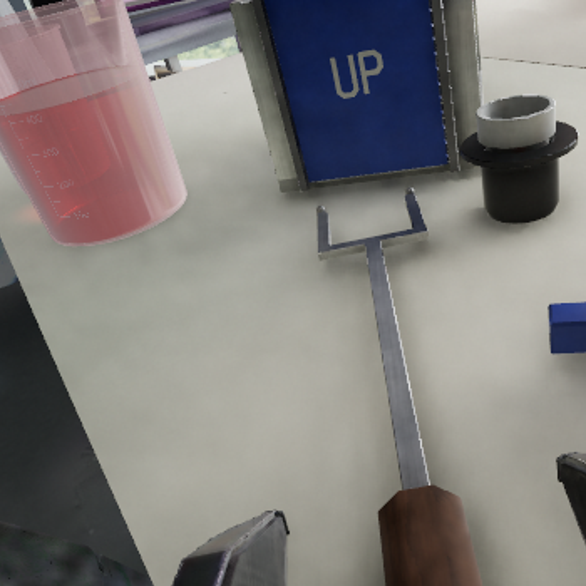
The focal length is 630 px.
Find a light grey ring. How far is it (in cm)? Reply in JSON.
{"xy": [524, 131], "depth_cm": 26.0}
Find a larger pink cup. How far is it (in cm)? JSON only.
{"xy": [113, 168], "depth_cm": 33.8}
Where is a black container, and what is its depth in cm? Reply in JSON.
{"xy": [511, 201], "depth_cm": 27.8}
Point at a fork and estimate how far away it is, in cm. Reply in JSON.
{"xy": [446, 561], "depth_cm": 13.0}
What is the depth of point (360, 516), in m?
0.169
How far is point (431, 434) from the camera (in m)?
0.189
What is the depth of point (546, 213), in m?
0.282
